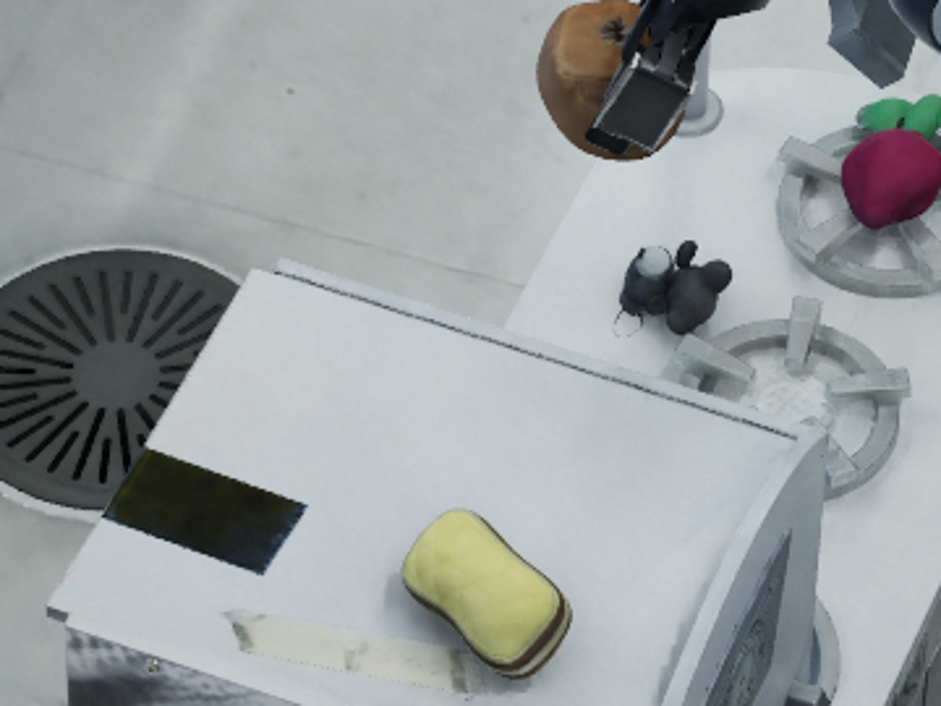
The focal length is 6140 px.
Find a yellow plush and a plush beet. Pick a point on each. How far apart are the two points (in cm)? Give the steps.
Yellow plush: pixel (511, 592), depth ~ 291.0 cm
Plush beet: pixel (903, 179), depth ~ 360.8 cm
Difference across the image ~ 26.7 cm
Depth difference = 360.8 - 291.0 = 69.8 cm
Straight-line distance = sqrt(difference across the image**2 + depth difference**2) = sqrt(26.7**2 + 69.8**2) = 74.7 cm
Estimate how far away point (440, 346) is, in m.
3.077
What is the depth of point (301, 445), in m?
3.027
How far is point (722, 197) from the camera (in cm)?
367.0
